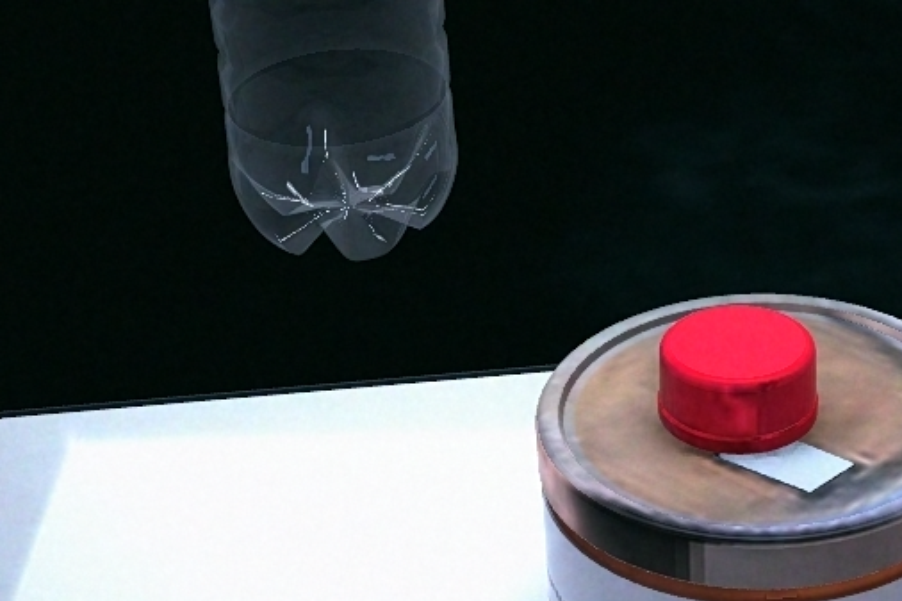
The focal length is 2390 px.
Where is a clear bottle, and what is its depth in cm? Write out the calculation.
Location: (295, 79)
Edges: (226, 136), (452, 114)
Size in the image = √((452 - 226)² + (136 - 114)²) = 227 px
True size ≈ 5.9 cm
Depth = focal length · true size / size in the image = 2390 · 5.9 / 227 = 62.1 cm
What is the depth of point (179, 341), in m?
0.604
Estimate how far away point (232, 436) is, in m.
0.557
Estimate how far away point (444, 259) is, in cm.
63.3
